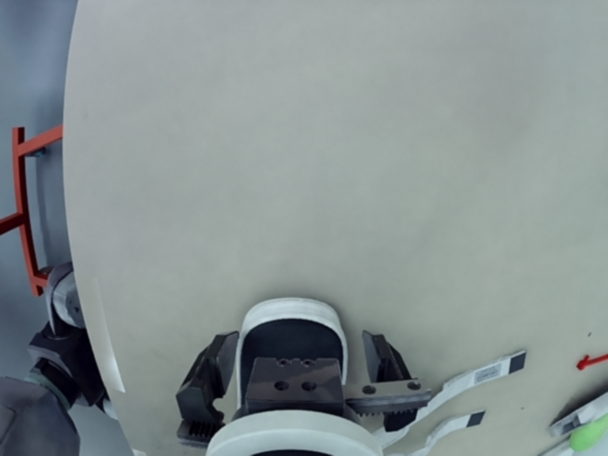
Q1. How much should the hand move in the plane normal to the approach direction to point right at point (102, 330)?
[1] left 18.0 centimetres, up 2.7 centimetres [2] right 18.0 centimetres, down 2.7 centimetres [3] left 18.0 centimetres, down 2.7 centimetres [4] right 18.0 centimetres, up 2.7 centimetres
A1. 3

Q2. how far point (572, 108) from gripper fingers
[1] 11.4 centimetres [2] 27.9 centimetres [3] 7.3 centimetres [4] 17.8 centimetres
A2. 2

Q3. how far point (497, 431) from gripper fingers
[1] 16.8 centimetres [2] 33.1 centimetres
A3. 2

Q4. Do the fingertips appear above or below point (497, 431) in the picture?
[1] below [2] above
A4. 2

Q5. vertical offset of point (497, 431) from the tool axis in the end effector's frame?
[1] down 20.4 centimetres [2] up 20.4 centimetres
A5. 1

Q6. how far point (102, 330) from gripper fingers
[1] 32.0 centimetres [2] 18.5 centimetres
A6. 2

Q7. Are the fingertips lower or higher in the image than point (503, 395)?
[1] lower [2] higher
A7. 2

